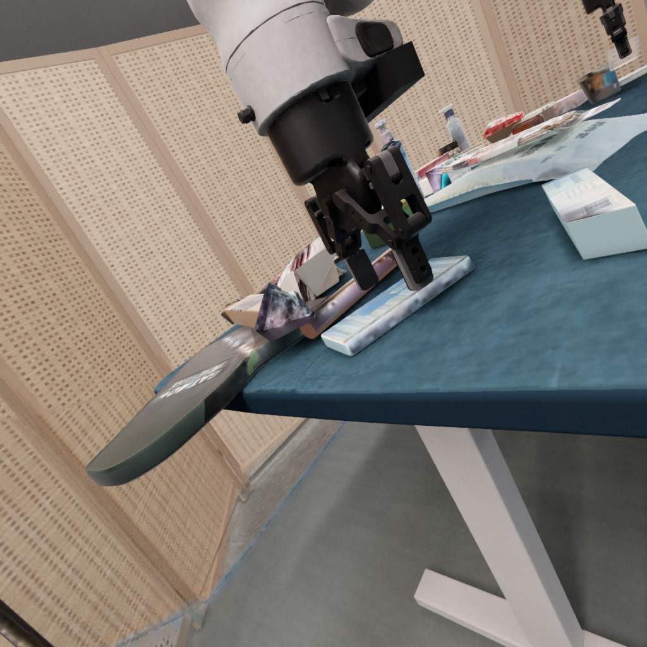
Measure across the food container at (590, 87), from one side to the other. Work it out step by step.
Physical size ≈ 6.5 cm
Edge pixels: (595, 74), (607, 97)
Size in pixels = sqrt((607 - 595)^2 + (97 - 74)^2) = 26 px
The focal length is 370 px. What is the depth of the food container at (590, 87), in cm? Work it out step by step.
Distance from the camera = focal length * physical size / size in pixels = 370 * 6.5 / 26 = 92.5 cm
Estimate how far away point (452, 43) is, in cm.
170.3
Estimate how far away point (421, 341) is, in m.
0.265
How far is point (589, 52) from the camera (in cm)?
154.5
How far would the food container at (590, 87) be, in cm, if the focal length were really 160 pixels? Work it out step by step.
Distance from the camera = focal length * physical size / size in pixels = 160 * 6.5 / 26 = 40.0 cm
